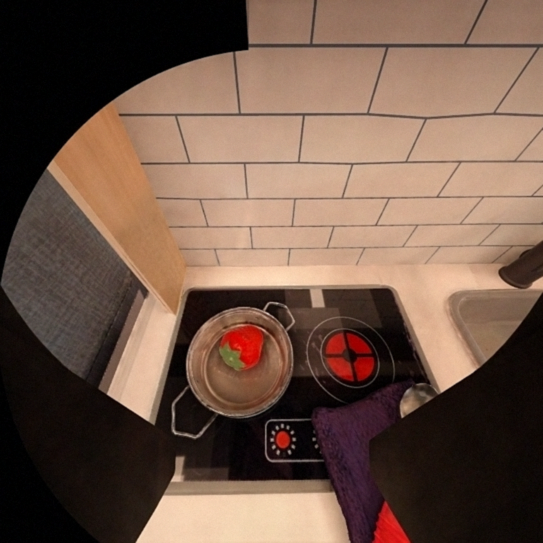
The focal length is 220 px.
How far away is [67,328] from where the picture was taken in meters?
0.260

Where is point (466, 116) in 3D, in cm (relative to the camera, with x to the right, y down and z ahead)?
(15.3, -12.2, 17.2)

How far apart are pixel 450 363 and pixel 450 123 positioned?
0.230 meters

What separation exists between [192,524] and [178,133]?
304mm

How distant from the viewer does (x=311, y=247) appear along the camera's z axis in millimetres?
287

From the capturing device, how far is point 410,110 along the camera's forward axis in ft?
0.553

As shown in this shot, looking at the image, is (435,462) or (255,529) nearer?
(435,462)

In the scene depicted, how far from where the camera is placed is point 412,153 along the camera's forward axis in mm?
194

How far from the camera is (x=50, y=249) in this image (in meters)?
0.241

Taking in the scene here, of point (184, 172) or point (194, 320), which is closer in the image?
point (184, 172)

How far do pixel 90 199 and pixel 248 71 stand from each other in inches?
5.32

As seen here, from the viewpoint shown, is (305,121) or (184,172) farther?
(184,172)

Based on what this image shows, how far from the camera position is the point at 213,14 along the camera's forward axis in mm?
13

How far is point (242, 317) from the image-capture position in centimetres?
24.5

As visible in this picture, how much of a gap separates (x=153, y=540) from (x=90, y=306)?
256mm

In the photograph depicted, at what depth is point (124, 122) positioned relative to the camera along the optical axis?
0.172 m

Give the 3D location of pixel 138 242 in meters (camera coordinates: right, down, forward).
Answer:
(-0.117, -0.025, 0.191)

